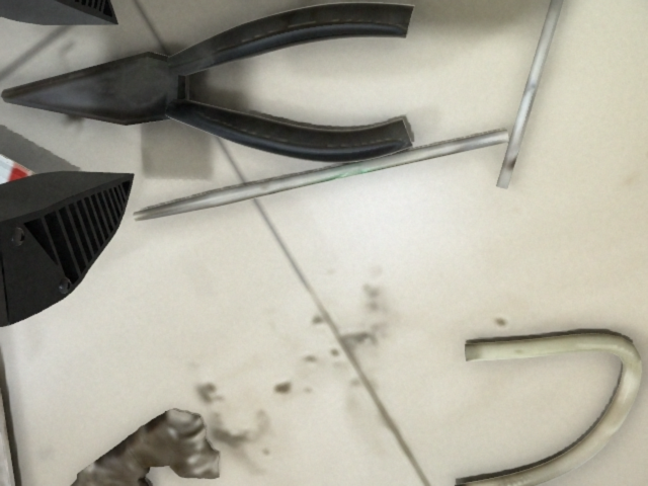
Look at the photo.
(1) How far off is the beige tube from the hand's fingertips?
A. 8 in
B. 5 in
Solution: A
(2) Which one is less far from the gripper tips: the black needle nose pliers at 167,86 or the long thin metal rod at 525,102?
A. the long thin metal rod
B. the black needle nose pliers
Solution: B
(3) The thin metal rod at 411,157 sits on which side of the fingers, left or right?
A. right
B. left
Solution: A
